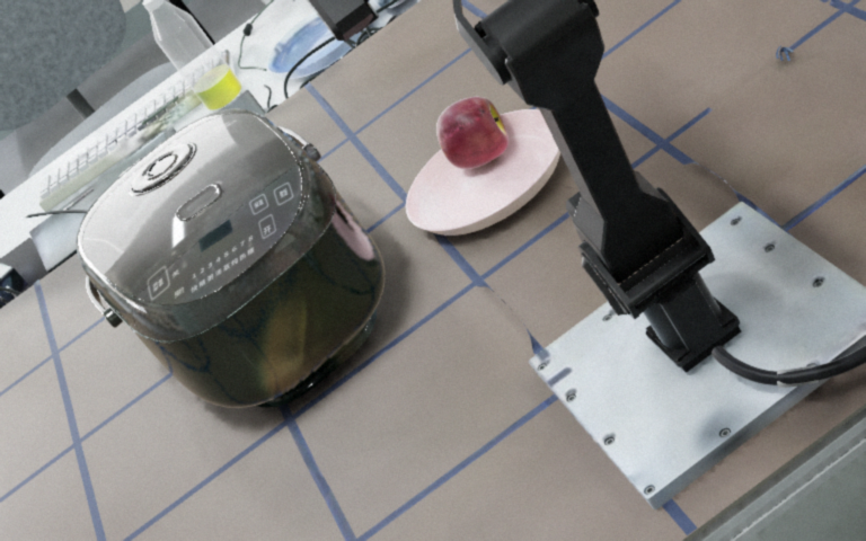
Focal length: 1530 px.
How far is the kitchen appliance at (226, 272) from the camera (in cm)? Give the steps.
Actual size ≈ 24.8 cm
Endpoints: (143, 343), (332, 183)
Size in pixels = sqrt((332 - 143)^2 + (343 - 183)^2) = 248 px
Depth = focal length * actual size / size in pixels = 1530 * 24.8 / 248 = 153.0 cm
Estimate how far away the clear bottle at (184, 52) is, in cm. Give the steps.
Actual size ≈ 7.2 cm
Endpoints: (171, 62), (207, 36)
Size in pixels = sqrt((207 - 171)^2 + (62 - 36)^2) = 44 px
Depth = focal length * actual size / size in pixels = 1530 * 7.2 / 44 = 250.4 cm
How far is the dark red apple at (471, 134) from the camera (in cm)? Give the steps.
Actual size ≈ 7.7 cm
Endpoints: (455, 102), (486, 163)
Size in pixels = sqrt((486 - 455)^2 + (163 - 102)^2) = 68 px
Depth = focal length * actual size / size in pixels = 1530 * 7.7 / 68 = 173.2 cm
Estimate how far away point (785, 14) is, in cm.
165.7
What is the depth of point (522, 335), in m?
1.48
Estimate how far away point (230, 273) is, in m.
1.48
